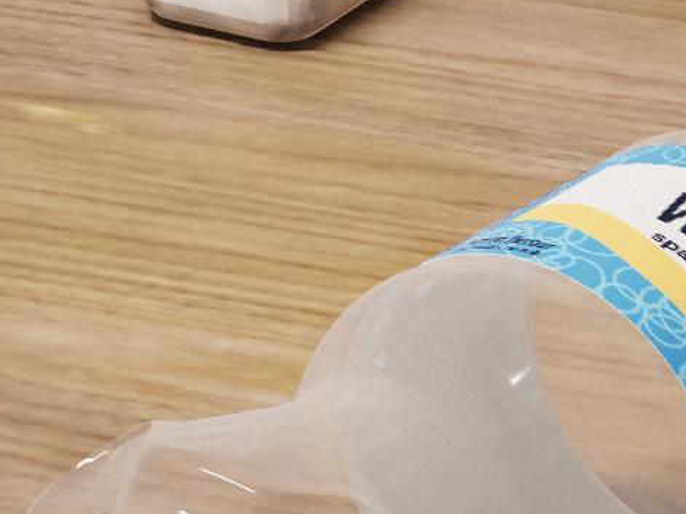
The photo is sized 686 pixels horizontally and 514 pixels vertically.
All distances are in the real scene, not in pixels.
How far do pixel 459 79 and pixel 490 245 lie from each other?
0.235 meters

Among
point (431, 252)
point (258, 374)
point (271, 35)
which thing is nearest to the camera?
point (258, 374)

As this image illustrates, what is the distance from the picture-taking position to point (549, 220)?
522 millimetres

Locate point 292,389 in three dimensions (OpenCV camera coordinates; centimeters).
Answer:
(-0.9, 2.3, 62.2)

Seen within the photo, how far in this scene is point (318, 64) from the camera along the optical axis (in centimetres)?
75.4

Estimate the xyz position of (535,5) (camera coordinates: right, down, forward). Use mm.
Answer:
(42, -55, 785)

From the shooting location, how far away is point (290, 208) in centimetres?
68.9

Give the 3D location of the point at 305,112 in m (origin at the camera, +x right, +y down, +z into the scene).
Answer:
(-0.008, -0.029, 0.731)

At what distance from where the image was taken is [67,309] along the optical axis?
649 millimetres

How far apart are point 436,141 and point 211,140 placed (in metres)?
0.045

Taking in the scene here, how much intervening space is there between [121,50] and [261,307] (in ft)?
0.413

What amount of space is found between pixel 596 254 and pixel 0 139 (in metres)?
0.233

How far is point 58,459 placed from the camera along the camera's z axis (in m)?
0.599

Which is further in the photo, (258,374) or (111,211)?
(111,211)

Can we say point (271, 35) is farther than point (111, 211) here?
Yes

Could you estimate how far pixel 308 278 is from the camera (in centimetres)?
66.1

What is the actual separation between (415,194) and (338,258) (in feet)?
0.107

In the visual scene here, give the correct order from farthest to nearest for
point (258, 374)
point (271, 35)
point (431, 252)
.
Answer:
point (271, 35) → point (431, 252) → point (258, 374)

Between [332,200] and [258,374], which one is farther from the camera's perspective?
[332,200]

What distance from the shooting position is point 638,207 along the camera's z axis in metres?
0.524

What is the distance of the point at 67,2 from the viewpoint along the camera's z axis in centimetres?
78.4

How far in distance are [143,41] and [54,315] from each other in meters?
0.131

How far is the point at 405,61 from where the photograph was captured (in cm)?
75.6
